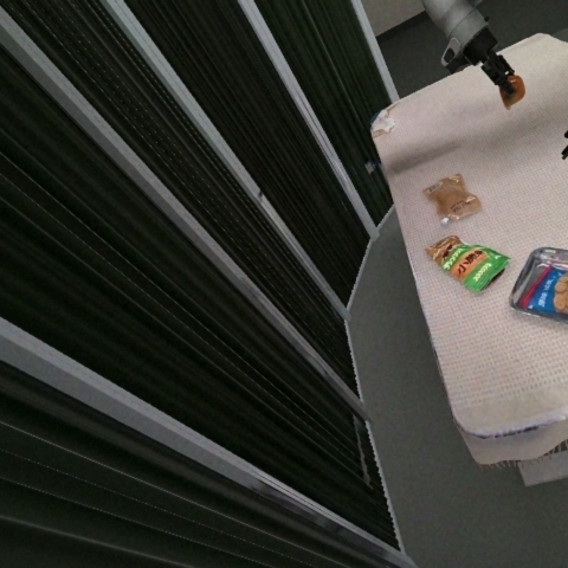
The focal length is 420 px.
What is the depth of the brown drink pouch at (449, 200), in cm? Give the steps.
Physical span ≈ 10.4 cm
Edge pixels: (435, 210), (467, 189)
Span in the image = √((467 − 435)² + (210 − 189)²) = 38 px
Depth = focal length × physical span / span in the image = 420 × 10.4 / 38 = 114.9 cm
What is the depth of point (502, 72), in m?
1.02
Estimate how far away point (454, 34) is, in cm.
102.6
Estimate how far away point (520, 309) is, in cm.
84.8
